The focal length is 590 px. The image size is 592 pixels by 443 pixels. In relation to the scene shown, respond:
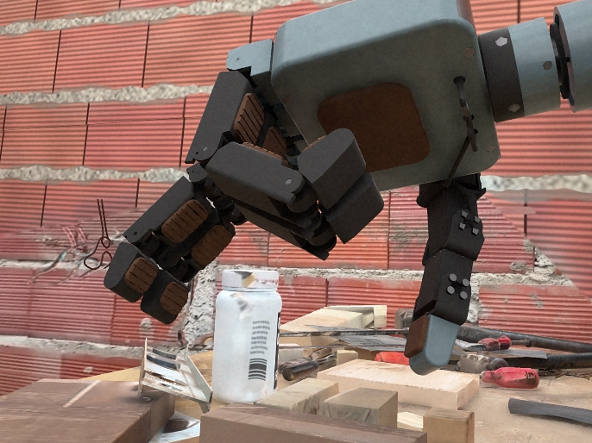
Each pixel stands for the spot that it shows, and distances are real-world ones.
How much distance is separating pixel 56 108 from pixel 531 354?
148.2 centimetres

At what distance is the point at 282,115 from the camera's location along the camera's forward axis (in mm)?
285

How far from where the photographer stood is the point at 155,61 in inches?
63.93

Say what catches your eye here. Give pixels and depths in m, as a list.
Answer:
- metal channel bar (191, 373): 0.650 m
- white glue bottle (246, 321): 0.637 m

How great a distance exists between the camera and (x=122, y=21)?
5.553ft

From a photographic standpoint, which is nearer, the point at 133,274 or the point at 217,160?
the point at 217,160

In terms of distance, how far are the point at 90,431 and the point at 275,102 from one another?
0.259 metres

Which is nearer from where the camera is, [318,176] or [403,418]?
[318,176]

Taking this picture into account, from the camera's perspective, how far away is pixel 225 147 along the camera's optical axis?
0.246 m

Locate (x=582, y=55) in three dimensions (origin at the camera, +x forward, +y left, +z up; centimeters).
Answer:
(23.5, -11.8, 6.8)

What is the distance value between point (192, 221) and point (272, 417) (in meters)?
0.118

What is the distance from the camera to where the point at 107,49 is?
1.700 metres

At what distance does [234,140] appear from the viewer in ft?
0.840

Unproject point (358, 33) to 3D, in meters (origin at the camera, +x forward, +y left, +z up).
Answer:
(0.240, -0.026, 0.078)

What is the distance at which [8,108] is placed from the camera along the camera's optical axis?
1830mm

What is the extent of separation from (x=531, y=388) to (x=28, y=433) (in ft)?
1.967

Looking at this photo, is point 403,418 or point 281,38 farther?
point 403,418

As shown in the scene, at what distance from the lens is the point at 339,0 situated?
142.1cm
